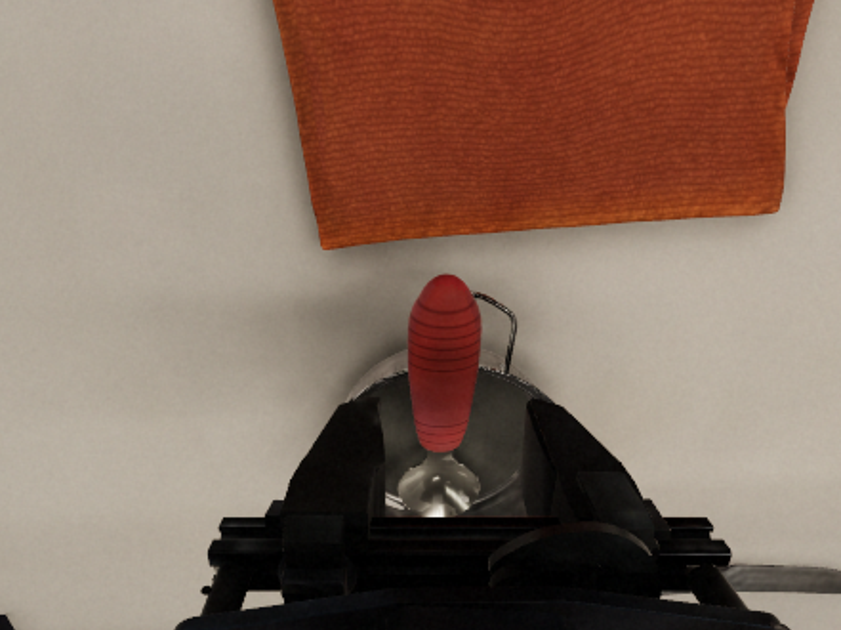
What movement along the gripper's own three axes takes its tips to point (136, 331)? Measure in millimeters. Tell me briefly.
=> 118 millimeters left, 0 millimeters up and 72 millimeters forward to reach point (136, 331).
tool tip to the red handled utensil, in tool frame
Measure in millimeters. Tell me briefly.
=> Shift 1 millimeter right, 23 millimeters up and 17 millimeters forward.
How distant is the grey knife from the gripper fingertips? Measure in millimeters. Tell me briefly.
=> About 250 millimeters from the grey knife.
